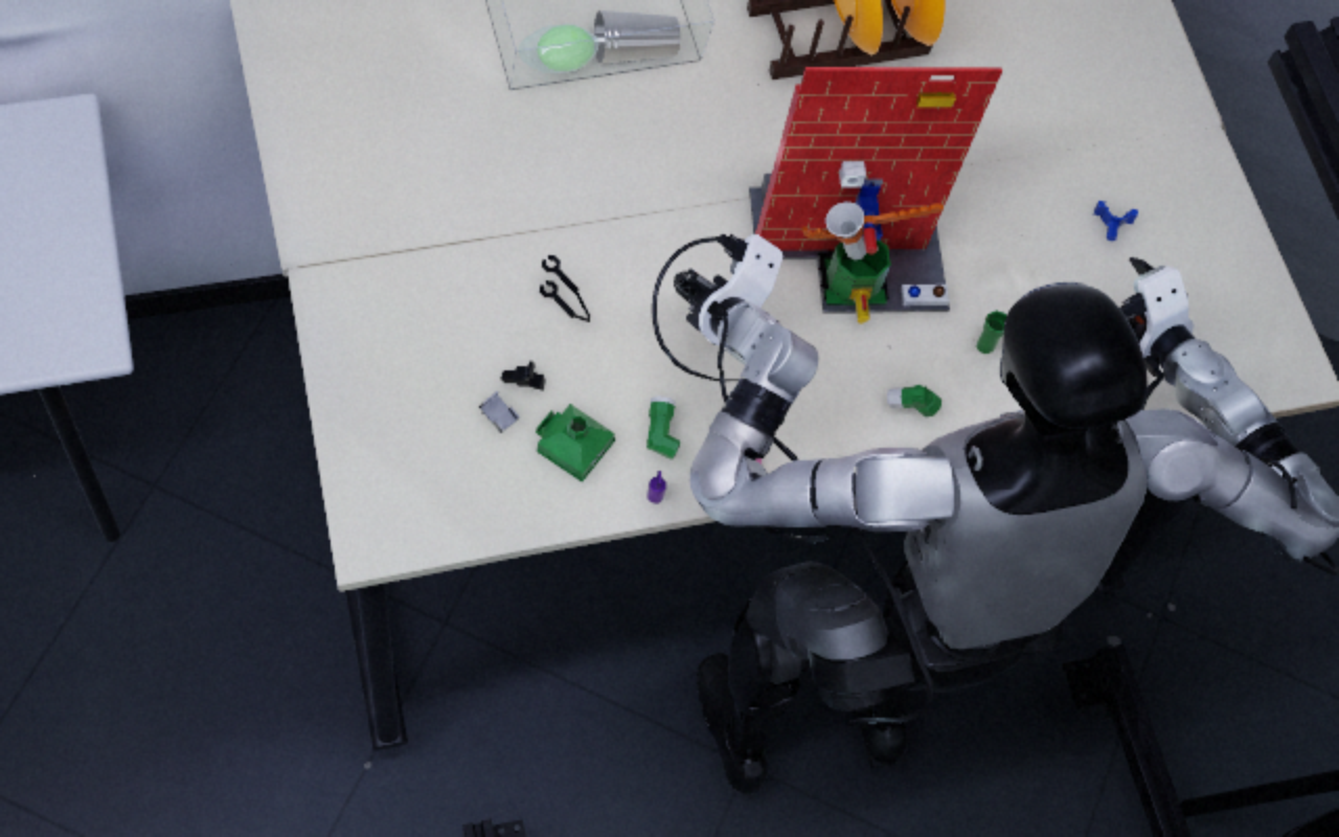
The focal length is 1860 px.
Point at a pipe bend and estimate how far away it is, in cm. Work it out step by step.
Pixel: (662, 430)
Endpoints: (662, 456), (666, 397)
Size in the image = √((666 - 662)² + (456 - 397)²) = 59 px
Actual size ≈ 6.7 cm
Depth = focal length × actual size / size in the image = 1860 × 6.7 / 59 = 211.2 cm
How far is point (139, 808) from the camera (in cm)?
263.2
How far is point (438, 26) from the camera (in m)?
2.333
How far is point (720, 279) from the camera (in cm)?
201.3
